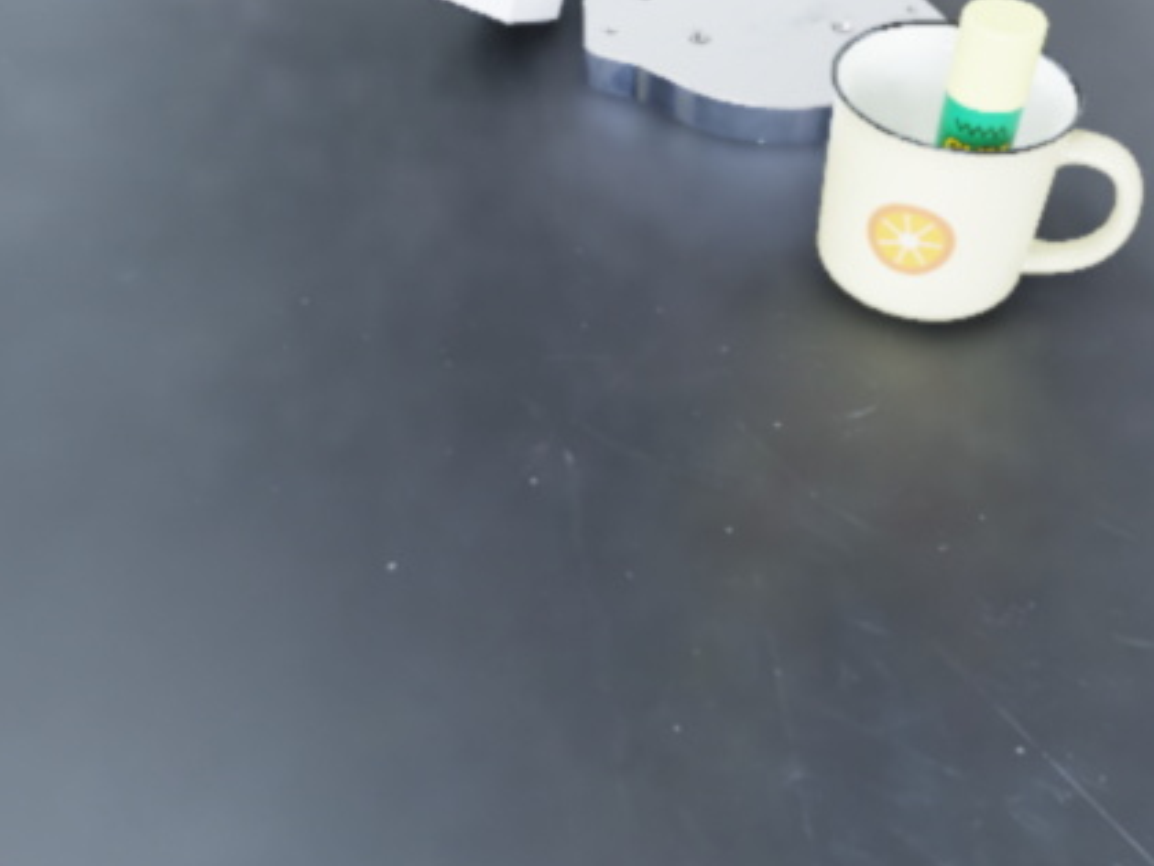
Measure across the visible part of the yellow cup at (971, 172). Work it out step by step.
Actual size ≈ 11.9 cm
Endpoints: (827, 161), (1142, 185)
Size in the image = sqrt((1142 - 827)^2 + (185 - 161)^2) = 316 px
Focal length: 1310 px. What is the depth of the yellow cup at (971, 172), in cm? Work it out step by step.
Depth = focal length * actual size / size in the image = 1310 * 11.9 / 316 = 49.3 cm
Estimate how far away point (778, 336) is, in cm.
52.3
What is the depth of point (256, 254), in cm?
54.3
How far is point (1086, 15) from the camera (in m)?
0.725
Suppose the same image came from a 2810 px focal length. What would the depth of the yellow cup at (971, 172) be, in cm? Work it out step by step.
Depth = focal length * actual size / size in the image = 2810 * 11.9 / 316 = 105.8 cm
